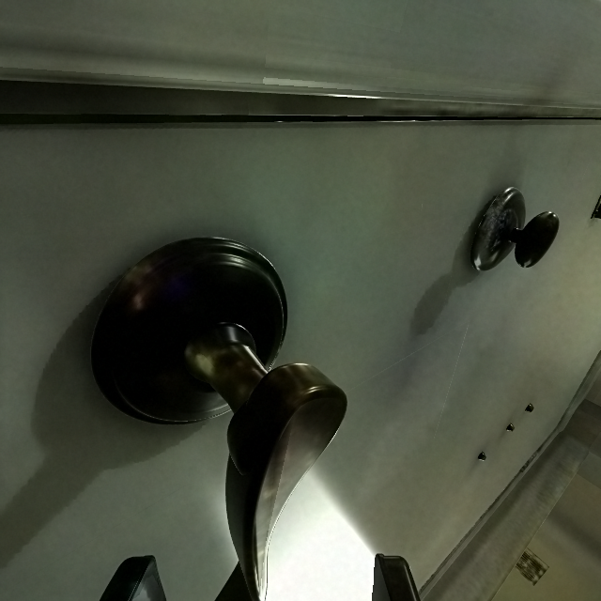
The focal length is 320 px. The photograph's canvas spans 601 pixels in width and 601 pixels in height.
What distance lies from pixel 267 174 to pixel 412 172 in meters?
0.075

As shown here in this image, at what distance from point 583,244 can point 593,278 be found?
0.152 m

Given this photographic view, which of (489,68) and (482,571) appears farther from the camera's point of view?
(482,571)

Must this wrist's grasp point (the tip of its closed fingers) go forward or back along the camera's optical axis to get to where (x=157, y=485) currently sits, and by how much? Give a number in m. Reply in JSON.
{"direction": "forward", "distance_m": 0.043}

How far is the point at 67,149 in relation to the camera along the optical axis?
0.235ft

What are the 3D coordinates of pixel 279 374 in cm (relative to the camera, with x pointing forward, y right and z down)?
(6.7, -0.4, 1.6)

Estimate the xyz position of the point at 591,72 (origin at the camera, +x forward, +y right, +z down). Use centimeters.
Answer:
(17.6, 16.2, -12.7)

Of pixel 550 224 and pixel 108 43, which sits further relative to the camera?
pixel 550 224

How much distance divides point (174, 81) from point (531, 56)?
0.156 meters

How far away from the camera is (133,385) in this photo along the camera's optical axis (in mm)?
89

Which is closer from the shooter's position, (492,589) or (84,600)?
(84,600)

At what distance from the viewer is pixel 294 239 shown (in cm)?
11.9

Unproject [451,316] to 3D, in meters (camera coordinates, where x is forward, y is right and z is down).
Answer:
(0.228, 0.109, 0.012)

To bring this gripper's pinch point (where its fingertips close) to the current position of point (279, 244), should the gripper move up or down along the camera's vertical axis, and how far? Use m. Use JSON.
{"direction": "up", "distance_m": 0.091}

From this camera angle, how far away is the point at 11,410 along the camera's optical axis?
86 millimetres

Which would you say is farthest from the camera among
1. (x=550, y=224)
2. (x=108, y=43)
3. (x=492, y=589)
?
(x=492, y=589)

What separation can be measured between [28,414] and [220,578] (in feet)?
0.544

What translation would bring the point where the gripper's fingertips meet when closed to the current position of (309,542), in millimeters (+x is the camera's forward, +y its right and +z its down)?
(156, 15, 114)

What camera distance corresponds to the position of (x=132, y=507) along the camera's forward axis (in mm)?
125

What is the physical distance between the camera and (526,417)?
2.026 ft

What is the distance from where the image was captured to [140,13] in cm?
6.1

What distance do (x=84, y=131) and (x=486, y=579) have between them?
118.4 cm

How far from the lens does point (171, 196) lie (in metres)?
0.088

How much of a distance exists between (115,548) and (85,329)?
0.102 meters

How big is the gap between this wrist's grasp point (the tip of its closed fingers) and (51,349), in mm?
83

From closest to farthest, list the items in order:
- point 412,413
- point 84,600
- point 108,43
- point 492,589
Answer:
point 108,43, point 84,600, point 412,413, point 492,589

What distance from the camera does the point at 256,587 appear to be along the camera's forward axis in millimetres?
82
